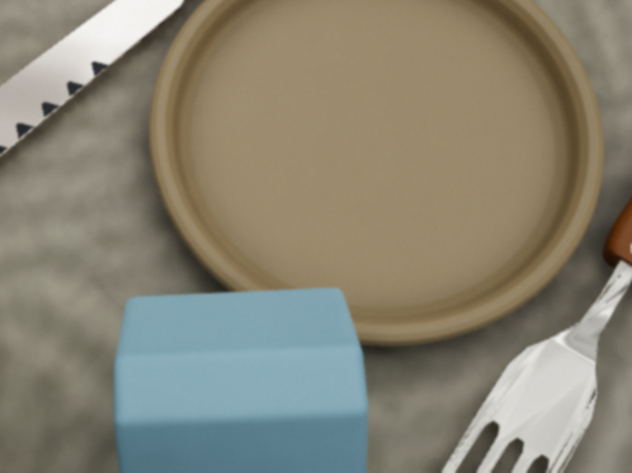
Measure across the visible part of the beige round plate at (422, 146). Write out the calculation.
Actual size ≈ 12.4 cm
Opposite edges: (168, 51), (589, 223)
Apparent size = √((589 − 168)² + (223 − 51)²) = 455 px
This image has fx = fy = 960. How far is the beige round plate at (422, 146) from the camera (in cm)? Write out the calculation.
Depth = focal length × actual size ÷ apparent size = 960 × 12.4 ÷ 455 = 26.2 cm
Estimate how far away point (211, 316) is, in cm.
19.1
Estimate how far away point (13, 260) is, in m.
0.26
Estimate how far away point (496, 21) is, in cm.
28.4
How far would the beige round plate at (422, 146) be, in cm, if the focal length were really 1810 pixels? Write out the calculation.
Depth = focal length × actual size ÷ apparent size = 1810 × 12.4 ÷ 455 = 49.3 cm
